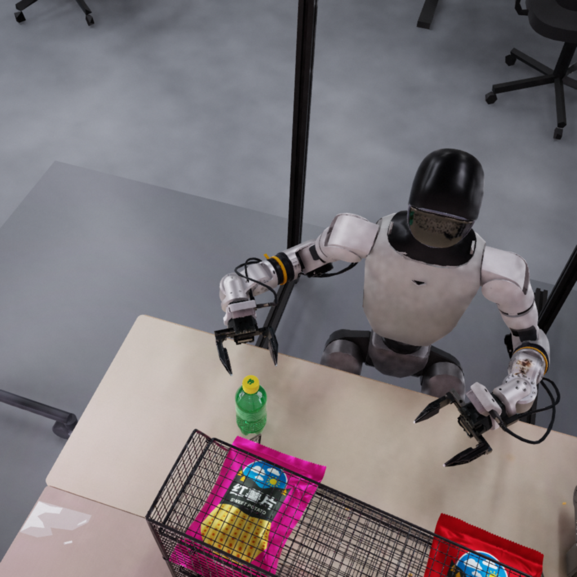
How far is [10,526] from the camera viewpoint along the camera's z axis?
1.954m

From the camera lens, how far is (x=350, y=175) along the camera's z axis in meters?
2.930

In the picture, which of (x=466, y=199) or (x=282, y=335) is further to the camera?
(x=282, y=335)

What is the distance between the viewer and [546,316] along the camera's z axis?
7.185 feet

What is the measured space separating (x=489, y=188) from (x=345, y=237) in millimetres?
1866

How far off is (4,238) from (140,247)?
526 mm

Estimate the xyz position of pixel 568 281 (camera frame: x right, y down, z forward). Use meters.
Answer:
(0.846, -0.021, 2.064)

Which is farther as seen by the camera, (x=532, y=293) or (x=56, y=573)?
(x=532, y=293)

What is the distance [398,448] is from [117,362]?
1.929 feet

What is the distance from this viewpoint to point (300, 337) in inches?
94.26

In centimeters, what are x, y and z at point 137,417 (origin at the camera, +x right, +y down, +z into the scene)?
(-29.3, 24.9, 132.5)

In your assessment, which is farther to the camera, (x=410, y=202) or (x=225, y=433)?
(x=225, y=433)

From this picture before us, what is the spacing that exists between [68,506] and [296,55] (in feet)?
3.919

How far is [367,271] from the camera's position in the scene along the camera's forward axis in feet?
4.131

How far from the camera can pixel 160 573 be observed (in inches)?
45.08

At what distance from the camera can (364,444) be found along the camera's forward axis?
1304 mm

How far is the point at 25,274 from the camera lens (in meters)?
2.531
